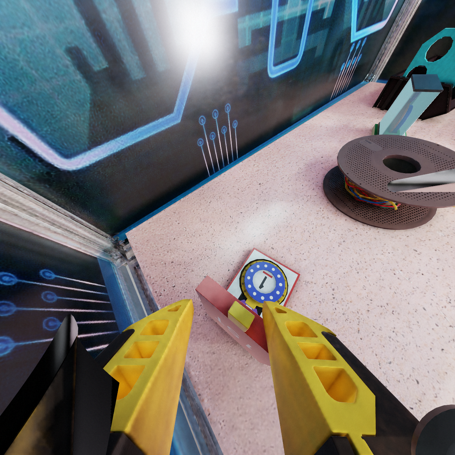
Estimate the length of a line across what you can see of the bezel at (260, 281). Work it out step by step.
True span ≈ 6.1 cm
Opposite edges: (244, 284), (284, 279)
Span in the image = √((284 − 244)² + (284 − 279)²) = 40 px
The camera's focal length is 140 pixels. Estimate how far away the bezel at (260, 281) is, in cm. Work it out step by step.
Depth = focal length × true span ÷ span in the image = 140 × 6.1 ÷ 40 = 21.4 cm
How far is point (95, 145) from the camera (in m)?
0.233
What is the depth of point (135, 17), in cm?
18.4
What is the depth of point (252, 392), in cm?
17.7
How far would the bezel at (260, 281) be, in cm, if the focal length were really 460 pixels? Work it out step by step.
Depth = focal length × true span ÷ span in the image = 460 × 6.1 ÷ 40 = 70.2 cm
